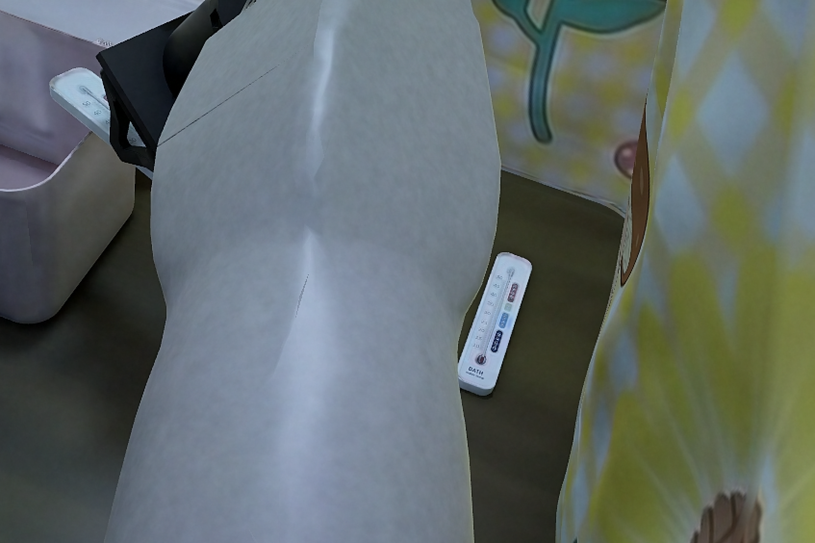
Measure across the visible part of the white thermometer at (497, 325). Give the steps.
Actual size ≈ 2.9 cm
Edge pixels: (475, 317), (512, 330)
Apparent size = √((512 - 475)² + (330 - 317)²) = 39 px
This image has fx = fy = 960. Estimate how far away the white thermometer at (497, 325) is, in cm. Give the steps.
Depth = focal length × actual size / apparent size = 960 × 2.9 / 39 = 71.4 cm
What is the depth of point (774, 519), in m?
0.262
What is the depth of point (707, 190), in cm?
28.6
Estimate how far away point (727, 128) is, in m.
0.276
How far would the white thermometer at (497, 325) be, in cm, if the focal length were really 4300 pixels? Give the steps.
Depth = focal length × actual size / apparent size = 4300 × 2.9 / 39 = 319.7 cm
